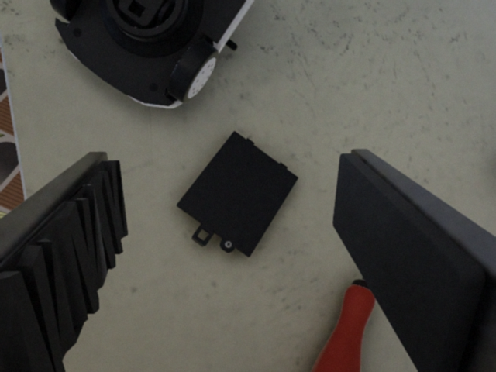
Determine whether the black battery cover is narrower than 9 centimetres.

yes

